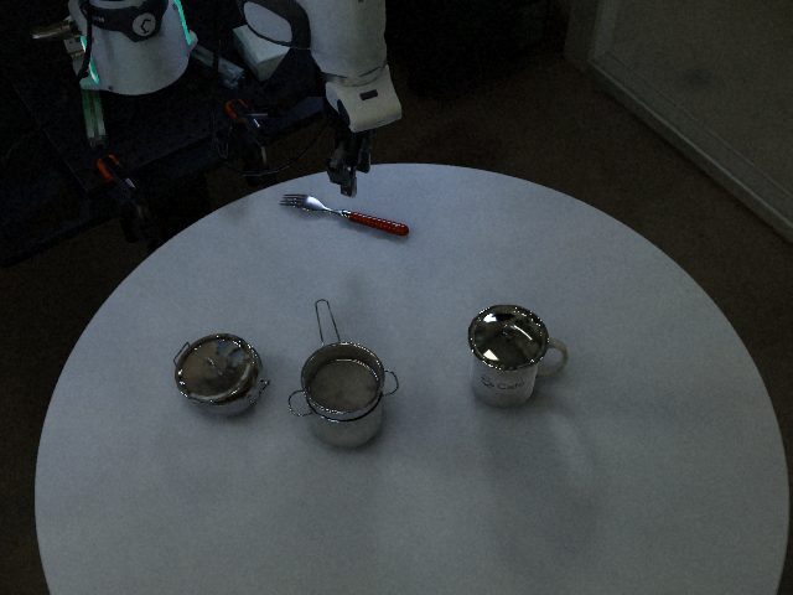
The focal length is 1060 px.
**Question:** Please give distance of the fork at column 305, row 203 from the tall silver pot at column 337, row 428. Give it in meters.
**Answer:** 0.39

**Question:** Please give distance of the lid at column 509, row 346 from the silver lid at column 212, row 374. Give it in meters.
**Answer:** 0.36

**Question:** Figure out whether the fork or the silver lid at column 212, row 374 is nearer the camera.
**Answer:** silver lid

**Question:** What's the grasp width for the lid at column 509, row 346? Give it in meters.
**Answer:** 0.10

